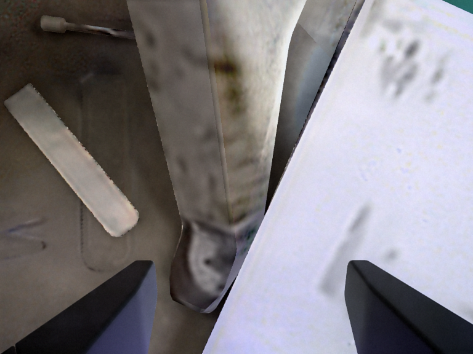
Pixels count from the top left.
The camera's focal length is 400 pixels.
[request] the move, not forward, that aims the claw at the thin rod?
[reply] 106 millimetres to the left and 57 millimetres up
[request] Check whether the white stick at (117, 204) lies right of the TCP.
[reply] nope
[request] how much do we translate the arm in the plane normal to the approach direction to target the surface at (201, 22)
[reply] 13 millimetres to the left and 56 millimetres up
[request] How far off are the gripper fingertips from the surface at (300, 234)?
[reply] 65 millimetres
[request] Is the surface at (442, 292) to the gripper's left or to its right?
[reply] right
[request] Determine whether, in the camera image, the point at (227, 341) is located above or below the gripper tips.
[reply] below
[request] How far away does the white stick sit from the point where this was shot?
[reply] 201 millimetres
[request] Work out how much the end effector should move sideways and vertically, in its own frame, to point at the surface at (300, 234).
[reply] 21 millimetres to the right and 20 millimetres down
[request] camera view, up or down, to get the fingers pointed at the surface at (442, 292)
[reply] down
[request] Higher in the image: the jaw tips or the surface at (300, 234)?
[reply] the surface at (300, 234)
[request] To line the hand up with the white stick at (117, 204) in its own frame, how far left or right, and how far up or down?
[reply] 63 millimetres to the left and 29 millimetres down
